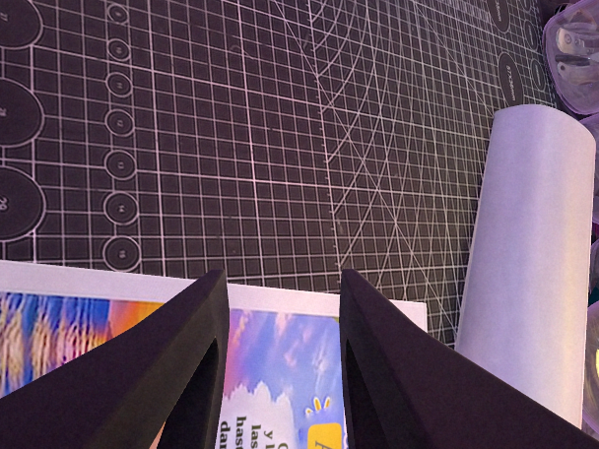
- end effector to the white paper roll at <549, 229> axial (centimetres): 19.1
- measured fingertip distance to the spot at <379, 60> (centimetres): 26.0
- left or right from the gripper to the white paper roll: right
- end effector lateral offset to the spot at <383, 127> (centimetres; positive means right): 5.8
- the spot at <561, 321> ahead of fingertips along the tool axis (centimetres): 13.9
- sideways offset of the spot at <561, 321> from fingertips (centimetres; use signs: + is right): 16.4
